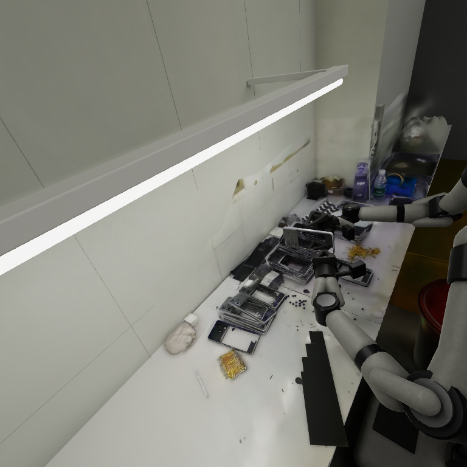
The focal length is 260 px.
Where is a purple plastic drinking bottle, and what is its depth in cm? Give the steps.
Pixel: (362, 191)
Edges: (358, 201), (361, 173)
Apparent span = sqrt((361 - 358)^2 + (201 - 173)^2) = 28 px
Physical span ≈ 16.0 cm
Depth = focal length * physical span / apparent span = 260 * 16.0 / 28 = 148.6 cm
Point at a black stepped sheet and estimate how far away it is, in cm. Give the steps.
Pixel: (322, 422)
Edges: (303, 395), (335, 388)
Apparent span = sqrt((335 - 303)^2 + (395 - 388)^2) = 33 px
Physical span ≈ 9.2 cm
Depth = focal length * physical span / apparent span = 260 * 9.2 / 33 = 72.5 cm
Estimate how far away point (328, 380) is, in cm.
75.9
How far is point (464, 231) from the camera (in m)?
0.437
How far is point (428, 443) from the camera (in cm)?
103.4
